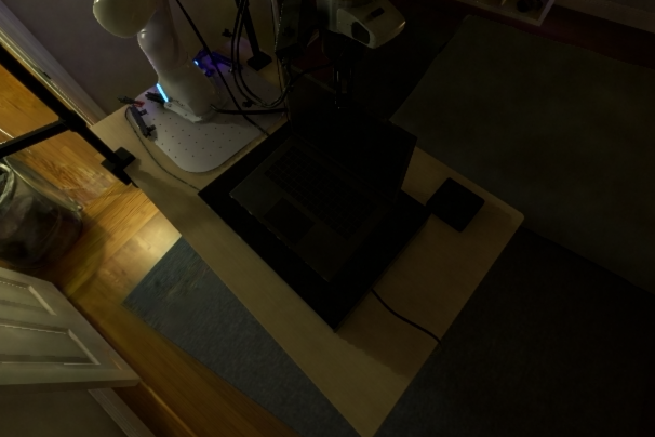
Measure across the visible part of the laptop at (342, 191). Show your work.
Actual size ≈ 33.9 cm
Endpoints: (273, 151), (385, 217)
Size in the image = √((385 − 273)² + (217 − 151)²) = 130 px
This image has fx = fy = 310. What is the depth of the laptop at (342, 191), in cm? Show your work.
Depth = focal length × actual size ÷ size in the image = 310 × 33.9 ÷ 130 = 80.8 cm
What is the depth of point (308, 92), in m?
0.663
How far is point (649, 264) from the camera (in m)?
1.278
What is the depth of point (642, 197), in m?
1.319
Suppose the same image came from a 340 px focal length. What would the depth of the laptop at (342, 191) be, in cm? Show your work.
Depth = focal length × actual size ÷ size in the image = 340 × 33.9 ÷ 130 = 88.7 cm
